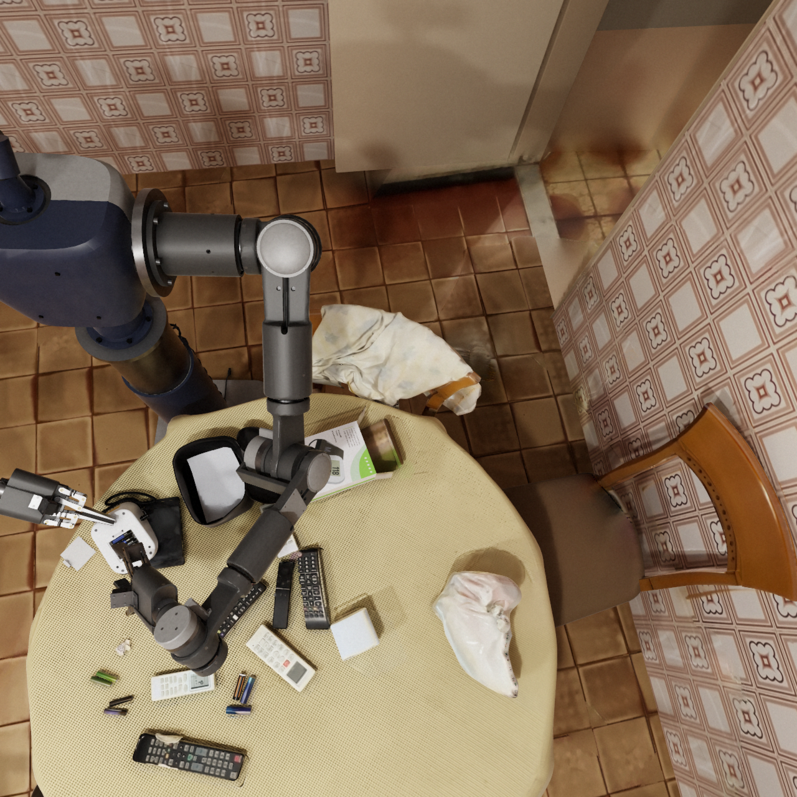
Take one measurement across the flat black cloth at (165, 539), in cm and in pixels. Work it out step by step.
Actual size ≈ 15.2 cm
Opposite edges: (160, 498), (169, 567)
Size in the image = √((169 - 160)² + (567 - 498)²) = 70 px
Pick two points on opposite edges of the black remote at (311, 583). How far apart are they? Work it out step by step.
Actual size ≈ 16.8 cm
Opposite edges: (306, 549), (318, 629)
Size in the image = √((318 - 306)² + (629 - 549)²) = 81 px
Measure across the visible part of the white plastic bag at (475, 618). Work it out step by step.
Actual size ≈ 21.7 cm
Opposite edges: (474, 678), (477, 571)
Size in the image = √((477 - 474)² + (678 - 571)²) = 107 px
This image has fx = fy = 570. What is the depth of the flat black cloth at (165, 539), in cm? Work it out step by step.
Distance = focal length × actual size / size in the image = 570 × 15.2 / 70 = 123.8 cm
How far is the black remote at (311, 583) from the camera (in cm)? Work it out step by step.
Distance = focal length × actual size / size in the image = 570 × 16.8 / 81 = 118.2 cm
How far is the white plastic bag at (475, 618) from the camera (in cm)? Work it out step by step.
Distance = focal length × actual size / size in the image = 570 × 21.7 / 107 = 115.6 cm
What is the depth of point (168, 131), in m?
2.35
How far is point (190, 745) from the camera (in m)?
1.11
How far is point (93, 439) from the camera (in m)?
2.13
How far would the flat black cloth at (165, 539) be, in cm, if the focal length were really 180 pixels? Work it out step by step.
Distance = focal length × actual size / size in the image = 180 × 15.2 / 70 = 39.1 cm
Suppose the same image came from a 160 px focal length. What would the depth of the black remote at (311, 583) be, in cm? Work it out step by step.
Distance = focal length × actual size / size in the image = 160 × 16.8 / 81 = 33.2 cm
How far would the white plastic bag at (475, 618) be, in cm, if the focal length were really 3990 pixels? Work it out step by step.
Distance = focal length × actual size / size in the image = 3990 × 21.7 / 107 = 809.2 cm
